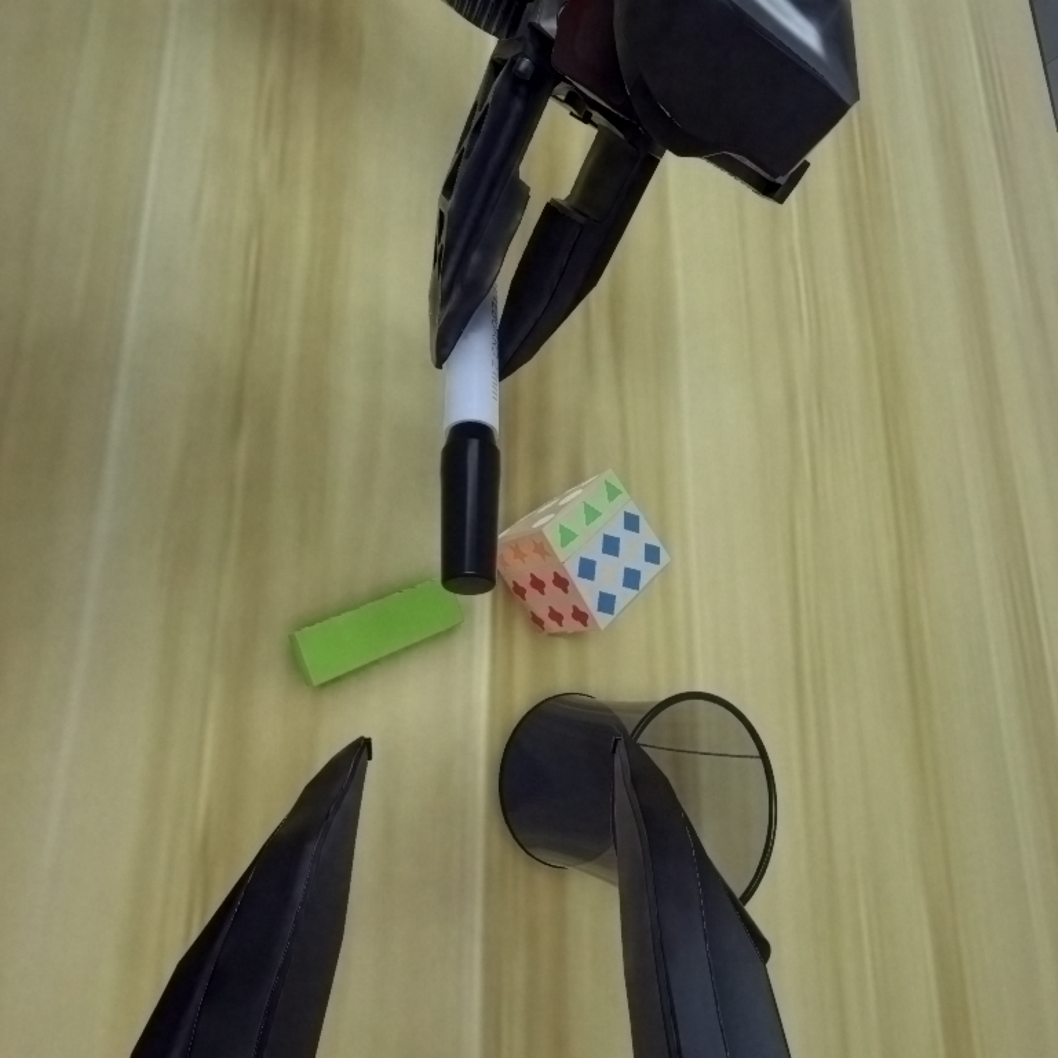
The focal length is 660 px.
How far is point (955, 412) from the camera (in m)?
0.622
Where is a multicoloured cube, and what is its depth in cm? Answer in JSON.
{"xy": [588, 536], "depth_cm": 30.1}
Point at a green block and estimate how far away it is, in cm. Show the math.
Pixel: (331, 660)
Edges: (297, 661), (457, 600)
Size in the image = √((457 − 297)² + (661 − 600)²) = 171 px
Physical size ≈ 7.4 cm
Distance from the camera = focal length × physical size ÷ size in the image = 660 × 7.4 ÷ 171 = 28.6 cm
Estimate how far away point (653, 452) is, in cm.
41.0
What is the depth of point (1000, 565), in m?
0.611
